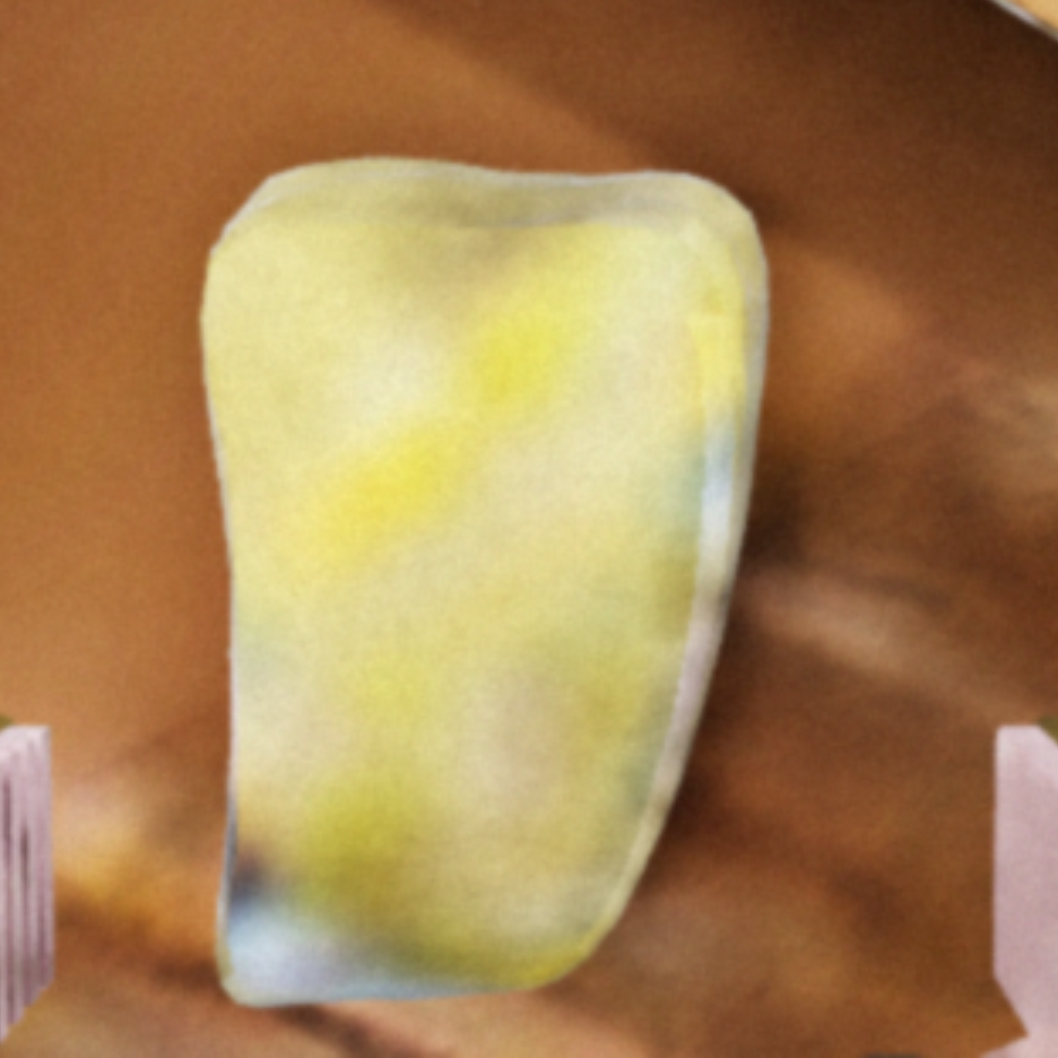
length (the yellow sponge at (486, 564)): 10.1cm
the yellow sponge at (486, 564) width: 5.7cm
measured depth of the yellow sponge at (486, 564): 22.9cm
